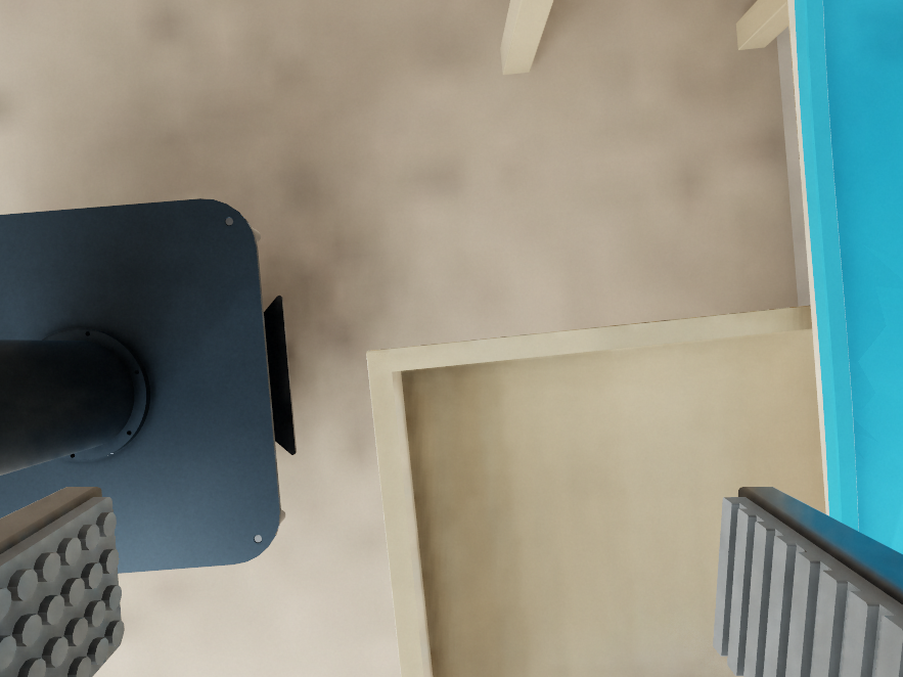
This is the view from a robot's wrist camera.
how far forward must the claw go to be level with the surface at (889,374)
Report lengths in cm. 10.1
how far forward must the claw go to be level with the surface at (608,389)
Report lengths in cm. 18.7
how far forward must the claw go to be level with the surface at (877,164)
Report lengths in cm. 11.2
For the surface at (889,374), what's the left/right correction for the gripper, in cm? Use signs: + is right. 15.0
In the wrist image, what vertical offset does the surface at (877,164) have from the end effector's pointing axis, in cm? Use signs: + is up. 7.8
